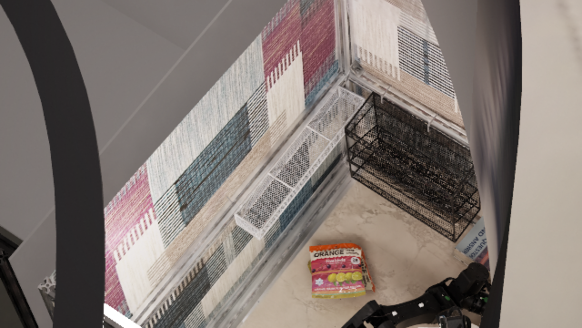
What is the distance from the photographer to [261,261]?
15.504 feet

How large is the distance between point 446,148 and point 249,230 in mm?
526

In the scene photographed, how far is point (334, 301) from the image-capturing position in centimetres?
460.7

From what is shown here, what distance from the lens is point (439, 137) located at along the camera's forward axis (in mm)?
4410

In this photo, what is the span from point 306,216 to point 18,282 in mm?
1150

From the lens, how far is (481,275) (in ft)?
14.489

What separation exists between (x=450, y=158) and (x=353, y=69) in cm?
32.4

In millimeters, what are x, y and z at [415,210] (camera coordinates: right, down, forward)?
(317, 117, 4627)

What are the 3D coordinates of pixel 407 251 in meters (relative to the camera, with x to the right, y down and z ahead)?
(0.300, 0.226, 4.661)

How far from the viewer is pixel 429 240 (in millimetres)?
4673

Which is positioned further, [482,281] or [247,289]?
[247,289]

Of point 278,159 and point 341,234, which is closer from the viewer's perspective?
point 278,159

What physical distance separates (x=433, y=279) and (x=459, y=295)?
197 mm

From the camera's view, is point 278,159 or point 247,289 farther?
point 247,289

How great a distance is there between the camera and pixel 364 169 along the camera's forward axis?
4568 millimetres

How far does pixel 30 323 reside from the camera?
3.967 meters

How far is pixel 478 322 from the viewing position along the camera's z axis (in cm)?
455.6
